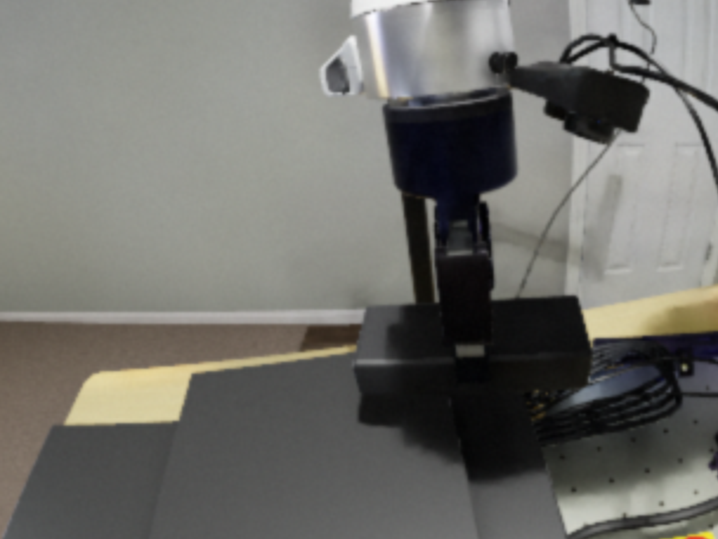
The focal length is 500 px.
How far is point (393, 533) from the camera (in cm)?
29.3
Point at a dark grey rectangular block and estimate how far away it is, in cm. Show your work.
Pixel: (397, 336)
Endpoints: (354, 353), (590, 341)
Size in the image = sqrt((590 - 354)**2 + (353 - 341)**2) = 236 px
Physical size ~ 15.7 cm
Depth = focal length * physical size / size in the image = 500 * 15.7 / 236 = 33.3 cm
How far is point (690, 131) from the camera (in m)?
1.54
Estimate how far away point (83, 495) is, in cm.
37.5
